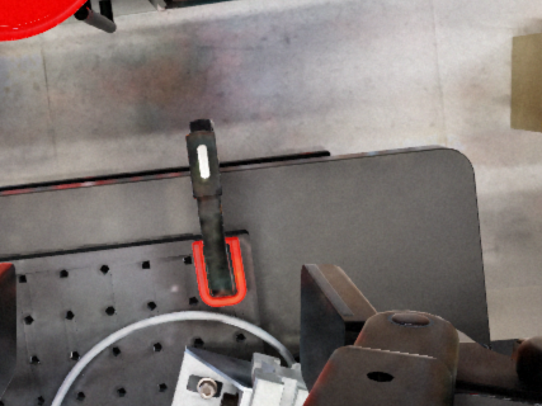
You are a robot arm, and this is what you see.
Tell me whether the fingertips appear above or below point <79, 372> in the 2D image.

In the 2D image, the fingertips are above point <79, 372>.

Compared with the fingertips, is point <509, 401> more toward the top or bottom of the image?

Point <509, 401> is closer to the bottom edge than the fingertips.

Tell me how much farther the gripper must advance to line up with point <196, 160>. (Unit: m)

0.261 m in the pointing direction.

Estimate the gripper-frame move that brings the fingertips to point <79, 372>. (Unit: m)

Go 0.057 m to the left, 0.131 m down and 0.292 m forward.

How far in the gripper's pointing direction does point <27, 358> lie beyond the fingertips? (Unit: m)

0.297 m from the fingertips.

